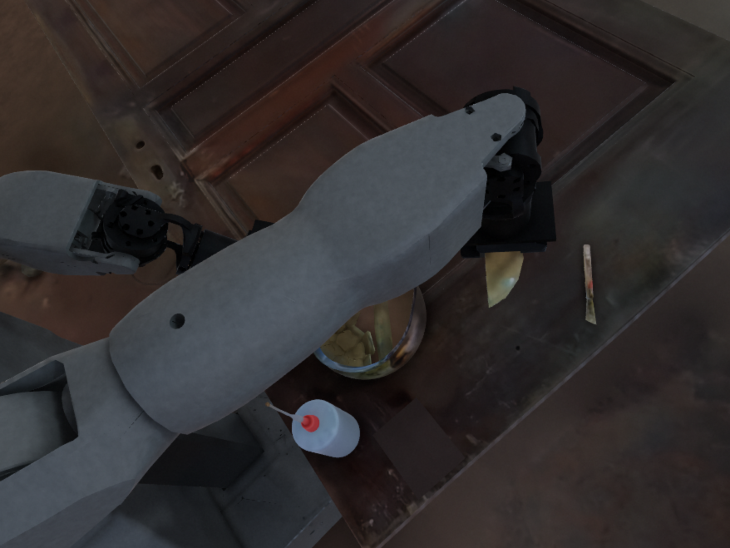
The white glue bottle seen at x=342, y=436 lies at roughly 0.533 meters from the camera.
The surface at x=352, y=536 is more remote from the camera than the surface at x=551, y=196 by 0.753 meters.
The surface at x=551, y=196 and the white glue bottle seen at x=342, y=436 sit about 0.337 meters from each other.
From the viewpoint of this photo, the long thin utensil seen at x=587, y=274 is 0.594 meters away.
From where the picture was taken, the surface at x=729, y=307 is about 1.221 meters away.
